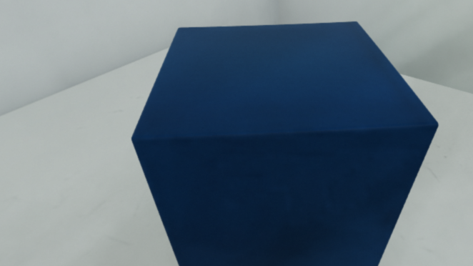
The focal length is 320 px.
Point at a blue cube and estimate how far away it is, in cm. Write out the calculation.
Pixel: (221, 117)
Edges: (139, 160), (427, 150)
Size in pixels = sqrt((427 - 139)^2 + (160 - 150)^2) = 288 px
Actual size: about 4.9 cm
Depth = focal length * actual size / size in pixels = 320 * 4.9 / 288 = 5.4 cm
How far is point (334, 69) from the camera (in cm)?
6.5
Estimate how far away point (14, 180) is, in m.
0.256
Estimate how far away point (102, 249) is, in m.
0.208
